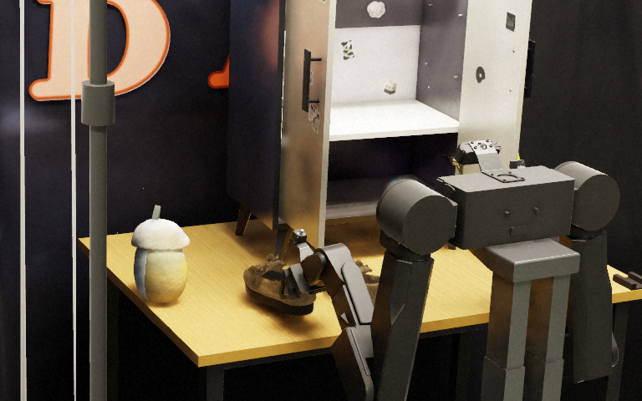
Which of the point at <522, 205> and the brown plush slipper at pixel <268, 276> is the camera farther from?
brown plush slipper at pixel <268, 276>
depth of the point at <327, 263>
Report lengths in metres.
3.05
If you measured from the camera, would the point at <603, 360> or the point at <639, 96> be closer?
point at <603, 360>
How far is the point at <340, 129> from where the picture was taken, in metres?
3.55
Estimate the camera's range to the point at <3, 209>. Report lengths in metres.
3.74
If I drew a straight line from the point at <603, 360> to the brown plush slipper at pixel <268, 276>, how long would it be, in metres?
0.77
